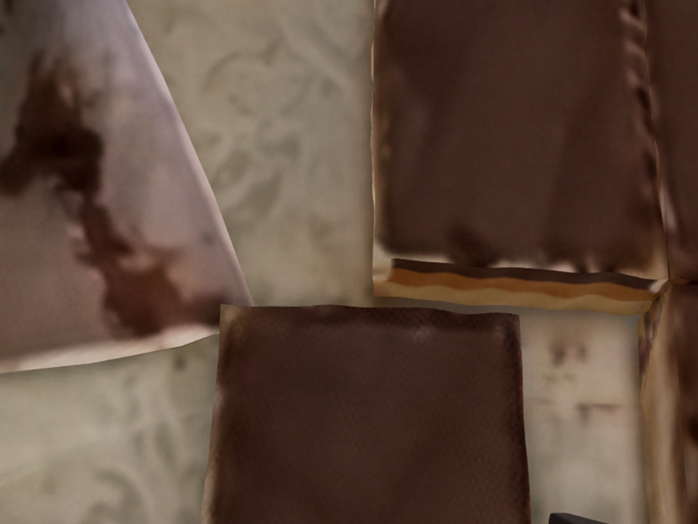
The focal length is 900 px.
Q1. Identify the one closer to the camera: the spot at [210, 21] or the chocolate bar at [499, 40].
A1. chocolate bar at [499, 40]

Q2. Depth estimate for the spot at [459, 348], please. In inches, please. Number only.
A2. 6.3

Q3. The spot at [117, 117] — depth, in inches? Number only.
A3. 8.0

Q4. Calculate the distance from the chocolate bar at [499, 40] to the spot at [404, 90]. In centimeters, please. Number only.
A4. 2.3

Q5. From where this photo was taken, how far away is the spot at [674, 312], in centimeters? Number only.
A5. 16.2

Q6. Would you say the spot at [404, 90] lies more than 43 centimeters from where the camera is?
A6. no

